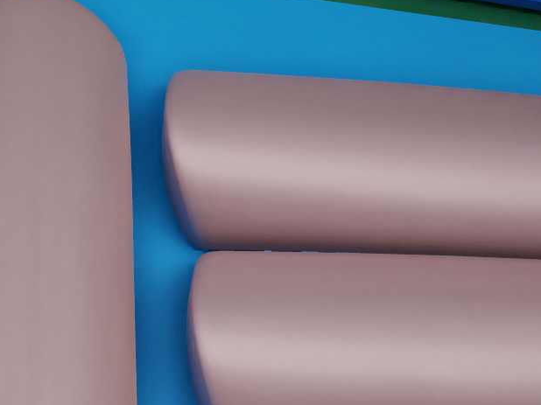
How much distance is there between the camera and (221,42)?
0.682 ft

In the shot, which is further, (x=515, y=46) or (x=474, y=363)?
(x=515, y=46)

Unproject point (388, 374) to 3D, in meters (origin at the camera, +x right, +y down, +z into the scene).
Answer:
(0.015, 0.022, 0.174)

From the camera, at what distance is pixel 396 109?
0.643 feet

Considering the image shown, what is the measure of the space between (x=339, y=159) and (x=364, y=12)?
43 mm

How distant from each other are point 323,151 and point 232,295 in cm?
2.8

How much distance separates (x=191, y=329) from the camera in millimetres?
170

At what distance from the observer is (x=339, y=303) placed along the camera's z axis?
6.93 inches

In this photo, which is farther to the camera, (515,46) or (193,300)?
(515,46)

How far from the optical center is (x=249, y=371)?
0.17 metres

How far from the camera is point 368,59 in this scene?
217 millimetres

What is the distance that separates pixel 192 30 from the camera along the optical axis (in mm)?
207

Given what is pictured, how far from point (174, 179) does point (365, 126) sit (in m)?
0.03

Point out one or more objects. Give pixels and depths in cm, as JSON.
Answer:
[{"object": "pink rod", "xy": [54, 205], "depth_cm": 15.8}]

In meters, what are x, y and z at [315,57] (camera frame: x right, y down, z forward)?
(0.007, -0.023, 0.213)

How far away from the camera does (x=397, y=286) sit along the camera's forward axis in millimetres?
181

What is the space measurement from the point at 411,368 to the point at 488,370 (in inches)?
0.44
